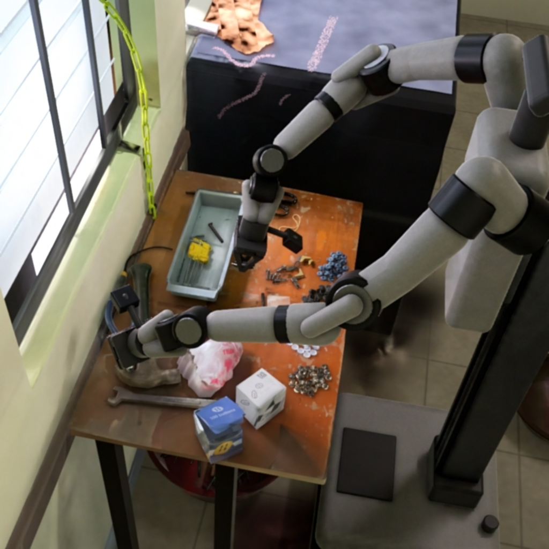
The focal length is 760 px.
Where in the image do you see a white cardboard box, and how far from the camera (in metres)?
[253,394], 1.432 metres

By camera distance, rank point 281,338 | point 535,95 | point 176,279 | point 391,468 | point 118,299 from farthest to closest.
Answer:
point 391,468 → point 176,279 → point 118,299 → point 281,338 → point 535,95

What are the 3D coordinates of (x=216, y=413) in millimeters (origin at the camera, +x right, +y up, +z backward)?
(-106, -252, -1389)

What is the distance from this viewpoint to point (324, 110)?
1.502m

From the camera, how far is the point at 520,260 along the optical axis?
4.448 ft

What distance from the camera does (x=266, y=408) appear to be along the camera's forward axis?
143.8 cm

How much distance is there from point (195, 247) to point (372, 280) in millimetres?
667

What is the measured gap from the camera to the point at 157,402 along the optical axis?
4.863 ft

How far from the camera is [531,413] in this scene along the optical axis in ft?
8.066

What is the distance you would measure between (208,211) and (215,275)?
8.35 inches

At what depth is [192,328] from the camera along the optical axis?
127.5cm

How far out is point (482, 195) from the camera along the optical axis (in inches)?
43.27

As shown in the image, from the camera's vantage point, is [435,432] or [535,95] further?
[435,432]

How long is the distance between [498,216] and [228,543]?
1063mm

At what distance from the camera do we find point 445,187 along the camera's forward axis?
3.708 ft

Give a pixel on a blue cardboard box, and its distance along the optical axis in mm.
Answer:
(225, 431), 1457 mm

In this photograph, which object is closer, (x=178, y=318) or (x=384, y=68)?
(x=178, y=318)

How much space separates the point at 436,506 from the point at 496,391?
1.602ft

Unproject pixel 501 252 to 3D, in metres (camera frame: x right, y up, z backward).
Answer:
(0.395, 0.038, -1.333)
